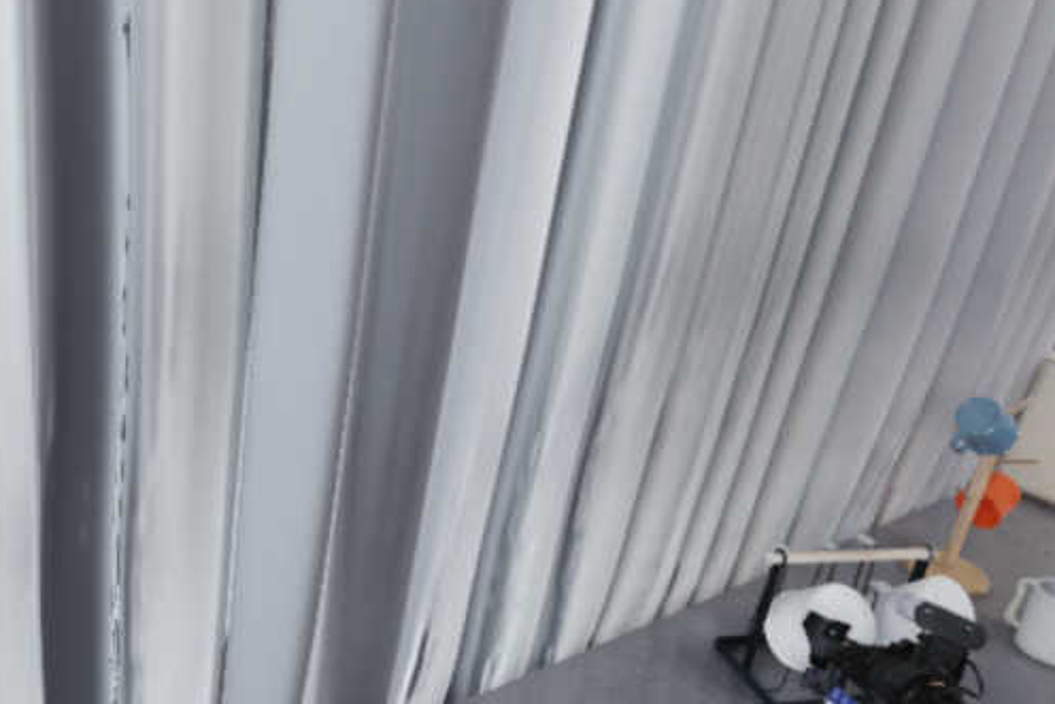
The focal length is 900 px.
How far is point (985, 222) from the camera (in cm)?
133.2
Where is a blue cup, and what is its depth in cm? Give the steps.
Location: (985, 432)
Opposite edges: (955, 426), (1018, 426)
Size in the image = 1018 - 955 = 63 px
Physical size: about 9.0 cm
Depth = focal length * physical size / size in the image = 900 * 9.0 / 63 = 128.6 cm
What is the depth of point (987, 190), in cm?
131.1
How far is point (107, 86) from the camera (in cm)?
57.0
